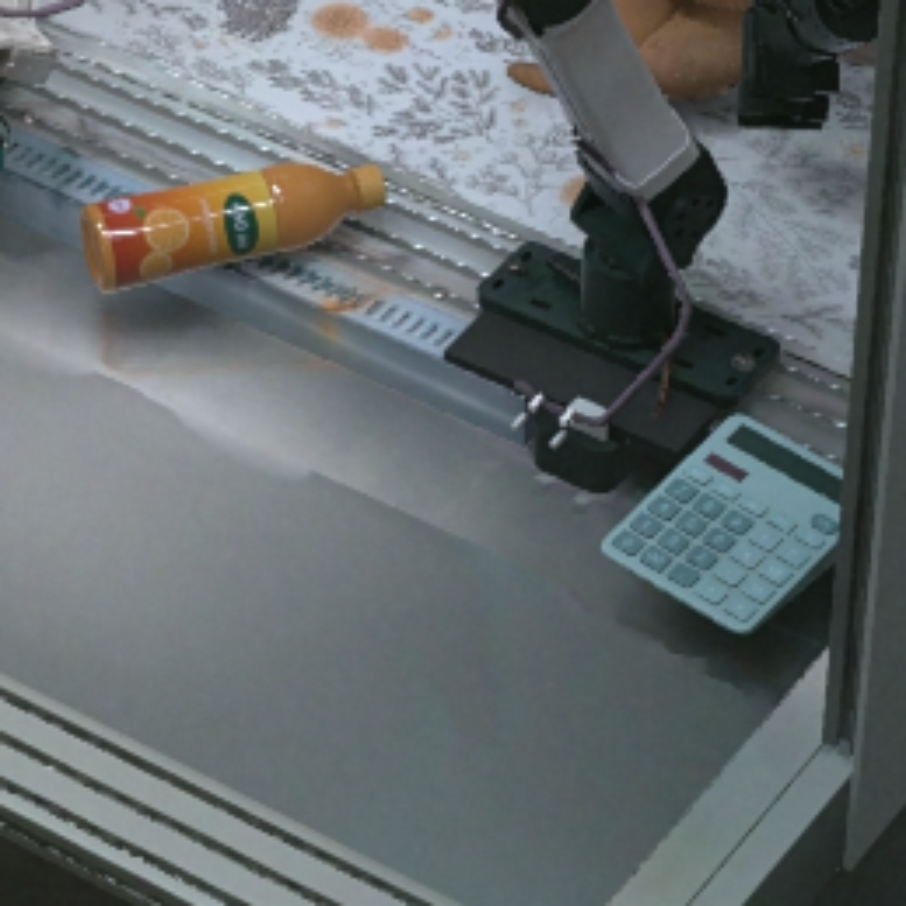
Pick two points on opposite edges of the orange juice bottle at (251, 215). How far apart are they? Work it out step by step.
Physical size ≈ 19.1 cm
Endpoints: (84, 251), (360, 193)
Size in the image = √((360 - 84)² + (251 - 193)²) = 282 px
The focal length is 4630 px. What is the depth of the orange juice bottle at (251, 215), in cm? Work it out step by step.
Distance from the camera = focal length · physical size / size in the image = 4630 · 19.1 / 282 = 313.6 cm
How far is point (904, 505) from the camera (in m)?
2.649
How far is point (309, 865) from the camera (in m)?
2.746
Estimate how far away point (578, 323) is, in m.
3.056
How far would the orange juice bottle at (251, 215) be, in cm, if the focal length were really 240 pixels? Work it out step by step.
Distance from the camera = focal length · physical size / size in the image = 240 · 19.1 / 282 = 16.3 cm
